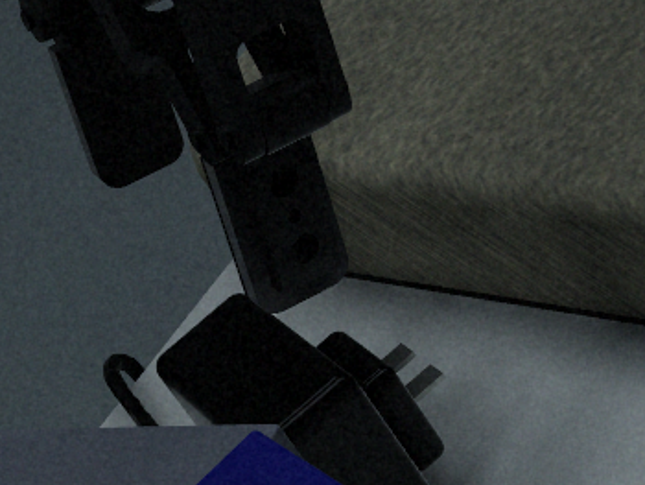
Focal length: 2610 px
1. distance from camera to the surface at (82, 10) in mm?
The surface at (82, 10) sits about 595 millimetres away.
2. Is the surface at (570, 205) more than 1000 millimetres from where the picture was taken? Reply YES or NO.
NO.
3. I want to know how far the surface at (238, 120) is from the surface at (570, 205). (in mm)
They're about 125 millimetres apart.
